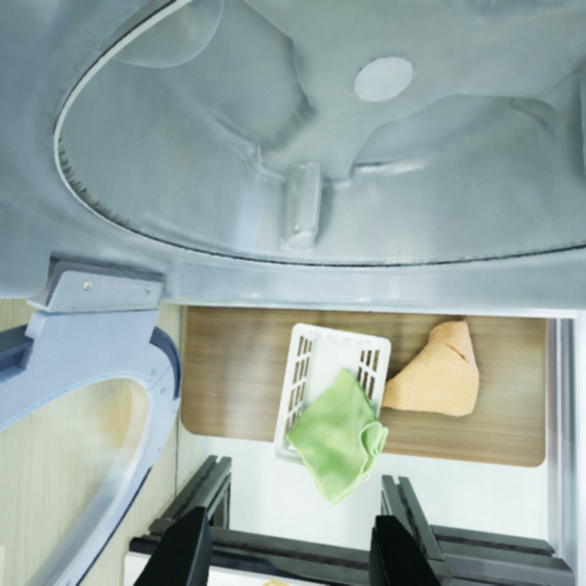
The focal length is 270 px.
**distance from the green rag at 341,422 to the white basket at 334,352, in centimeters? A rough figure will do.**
8

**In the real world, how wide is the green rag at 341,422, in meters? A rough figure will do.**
0.10

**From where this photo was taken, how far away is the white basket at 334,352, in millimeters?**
338

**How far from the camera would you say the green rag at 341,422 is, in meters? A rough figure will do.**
0.30

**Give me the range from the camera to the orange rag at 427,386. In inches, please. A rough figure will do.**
12

